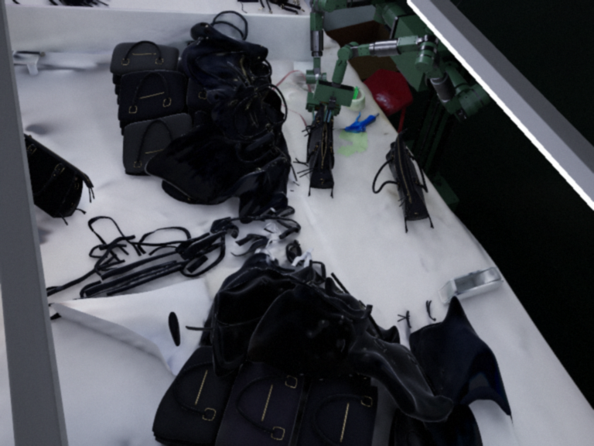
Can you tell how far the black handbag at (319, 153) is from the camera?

2.27 metres.

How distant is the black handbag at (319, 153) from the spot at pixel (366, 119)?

0.51 metres.

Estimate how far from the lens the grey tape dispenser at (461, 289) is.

2.11 metres.

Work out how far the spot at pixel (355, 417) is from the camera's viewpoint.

1.54 metres.

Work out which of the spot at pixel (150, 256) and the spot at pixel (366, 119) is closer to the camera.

The spot at pixel (150, 256).

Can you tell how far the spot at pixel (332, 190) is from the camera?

2.40 metres.

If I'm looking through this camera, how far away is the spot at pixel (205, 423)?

1.59 metres.

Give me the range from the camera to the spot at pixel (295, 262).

2.06 metres.

